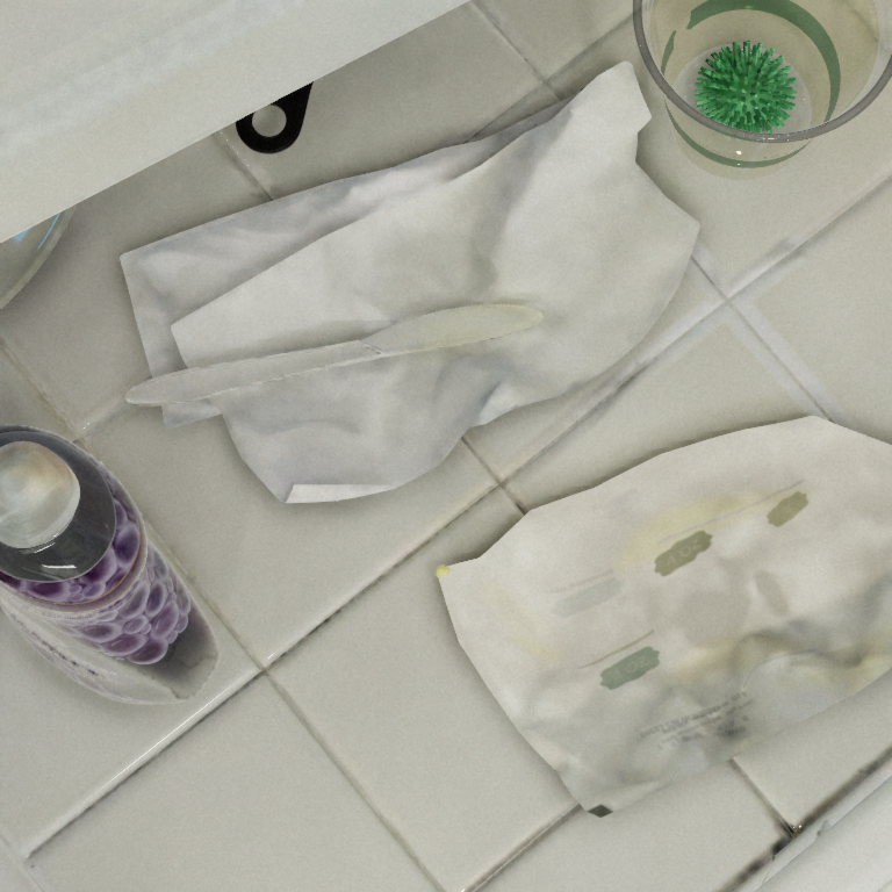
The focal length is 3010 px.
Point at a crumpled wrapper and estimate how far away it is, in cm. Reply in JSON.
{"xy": [728, 534], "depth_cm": 110.8}
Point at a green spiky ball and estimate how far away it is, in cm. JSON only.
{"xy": [745, 87], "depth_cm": 111.2}
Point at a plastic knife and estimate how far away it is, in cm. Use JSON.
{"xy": [159, 389], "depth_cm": 111.6}
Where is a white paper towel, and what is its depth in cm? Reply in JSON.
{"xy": [602, 285], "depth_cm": 112.5}
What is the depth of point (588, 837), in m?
1.08
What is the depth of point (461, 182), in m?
1.12
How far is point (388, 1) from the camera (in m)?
0.61
